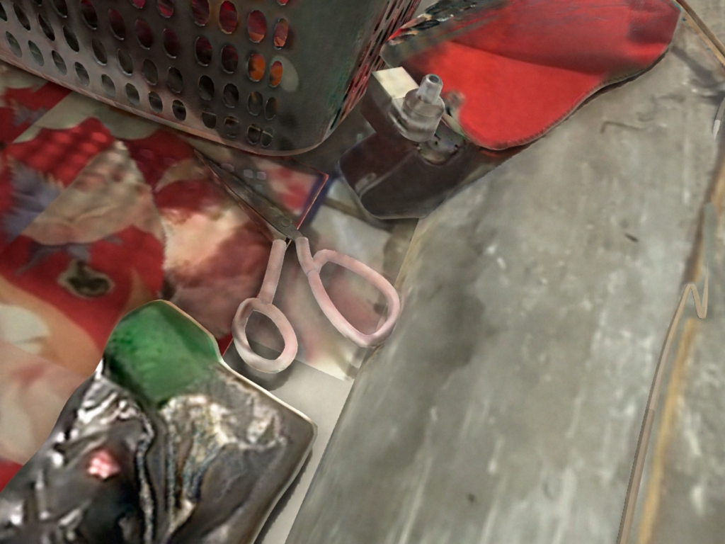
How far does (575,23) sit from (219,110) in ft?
0.86

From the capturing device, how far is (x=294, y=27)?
0.31 meters

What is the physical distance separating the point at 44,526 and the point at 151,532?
0.04 meters

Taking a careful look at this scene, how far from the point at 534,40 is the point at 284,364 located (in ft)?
0.90

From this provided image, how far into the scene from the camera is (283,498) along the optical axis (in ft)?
0.97

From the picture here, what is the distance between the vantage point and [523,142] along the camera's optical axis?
378 mm

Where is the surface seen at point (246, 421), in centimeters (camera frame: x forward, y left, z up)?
(29.0, 5.8, -7.4)

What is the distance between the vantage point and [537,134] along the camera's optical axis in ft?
1.25

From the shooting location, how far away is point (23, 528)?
0.802 feet

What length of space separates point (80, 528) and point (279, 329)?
0.14 m

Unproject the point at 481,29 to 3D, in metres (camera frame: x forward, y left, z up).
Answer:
(0.398, -0.080, 0.165)

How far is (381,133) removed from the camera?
36.1 centimetres

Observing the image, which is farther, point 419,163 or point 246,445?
point 419,163

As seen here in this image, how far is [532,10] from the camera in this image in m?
0.42

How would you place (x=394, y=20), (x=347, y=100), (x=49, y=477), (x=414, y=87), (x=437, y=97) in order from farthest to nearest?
1. (x=347, y=100)
2. (x=394, y=20)
3. (x=414, y=87)
4. (x=437, y=97)
5. (x=49, y=477)

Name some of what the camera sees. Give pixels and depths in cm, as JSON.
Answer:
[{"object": "grey plastic basket", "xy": [317, 94], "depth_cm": 36.3}, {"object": "pink scissors", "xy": [268, 212], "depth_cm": 37.6}]

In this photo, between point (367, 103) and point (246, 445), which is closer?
point (246, 445)

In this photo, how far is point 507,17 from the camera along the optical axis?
411 millimetres
